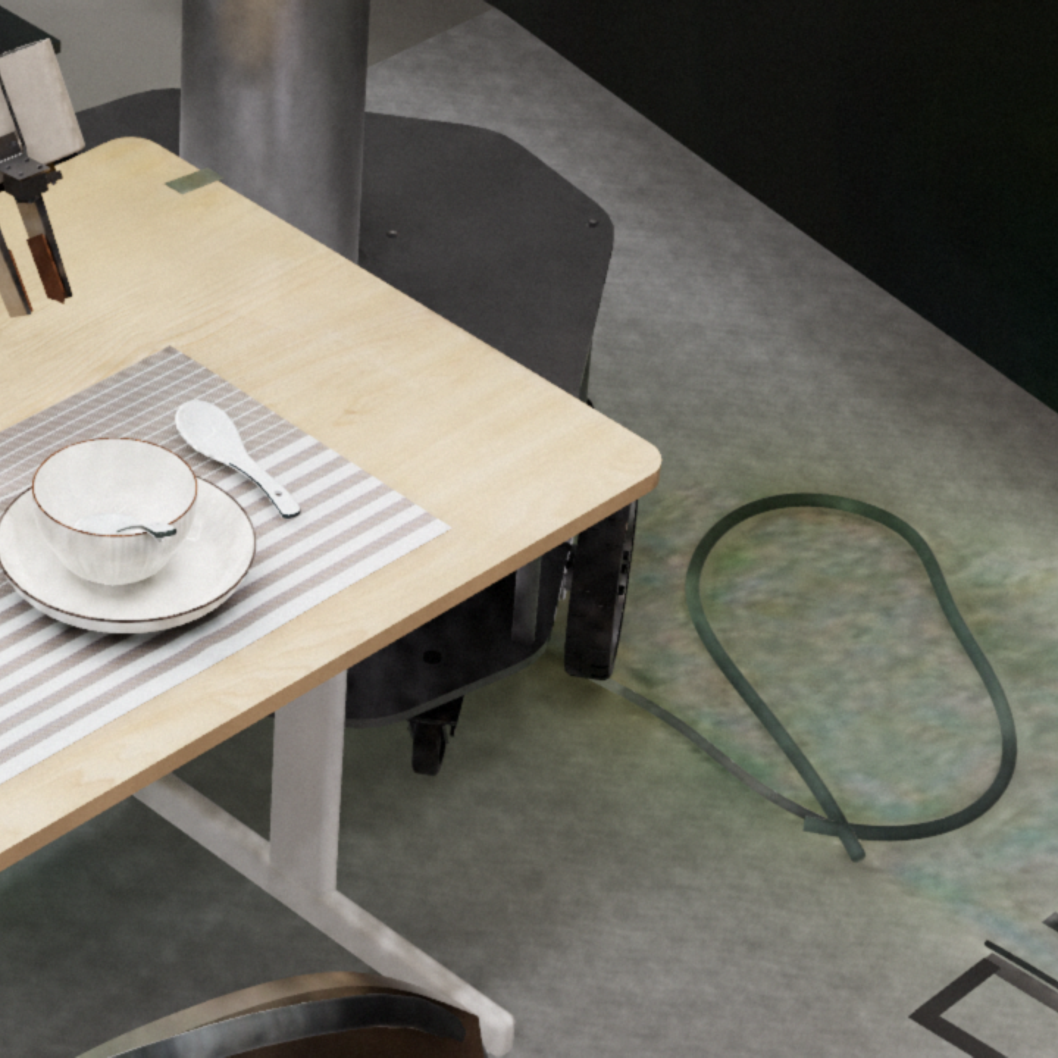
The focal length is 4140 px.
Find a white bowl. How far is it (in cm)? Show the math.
Position in the image: (113, 482)
Endpoints: (34, 511), (195, 511)
Apparent size = 195 − 34 = 161 px
Physical size ≈ 11.1 cm
Depth = focal length × physical size / apparent size = 4140 × 11.1 / 161 = 285.4 cm
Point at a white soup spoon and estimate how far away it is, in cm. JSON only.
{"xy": [210, 423], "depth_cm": 303.7}
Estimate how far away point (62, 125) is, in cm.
298.1
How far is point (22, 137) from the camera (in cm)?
295.6
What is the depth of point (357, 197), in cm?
354.3
